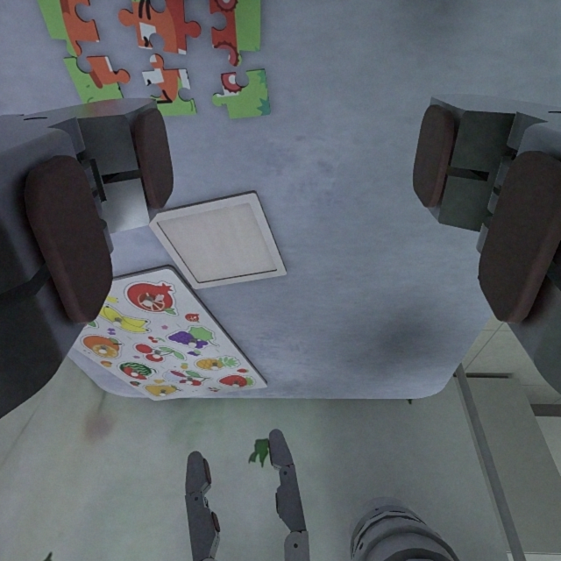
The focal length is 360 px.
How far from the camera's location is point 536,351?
0.061 metres

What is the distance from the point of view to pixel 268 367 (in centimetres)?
55.6

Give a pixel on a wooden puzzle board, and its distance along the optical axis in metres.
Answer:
(237, 250), 0.361 metres

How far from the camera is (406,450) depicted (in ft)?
1.965

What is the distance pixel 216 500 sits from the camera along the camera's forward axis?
1.908 feet

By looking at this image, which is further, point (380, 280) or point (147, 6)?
point (380, 280)

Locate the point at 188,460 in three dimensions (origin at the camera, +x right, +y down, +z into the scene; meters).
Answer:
(-0.129, 0.254, 0.513)

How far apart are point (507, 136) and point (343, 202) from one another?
224 mm

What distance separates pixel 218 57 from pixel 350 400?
58.2 cm

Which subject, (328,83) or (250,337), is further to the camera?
(250,337)

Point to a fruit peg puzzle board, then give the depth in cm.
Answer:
[162, 326], 46.2 cm

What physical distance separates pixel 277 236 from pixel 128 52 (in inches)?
7.17

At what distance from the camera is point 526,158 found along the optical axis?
6.5 cm

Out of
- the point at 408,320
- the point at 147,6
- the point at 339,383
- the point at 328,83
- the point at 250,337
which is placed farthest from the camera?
the point at 339,383

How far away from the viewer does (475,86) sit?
242 mm

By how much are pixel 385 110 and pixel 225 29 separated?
0.385 feet

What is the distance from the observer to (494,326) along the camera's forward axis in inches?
69.19

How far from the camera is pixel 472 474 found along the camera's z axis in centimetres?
57.0

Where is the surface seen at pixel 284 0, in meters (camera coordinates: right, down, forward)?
(0.002, -0.161, 0.210)
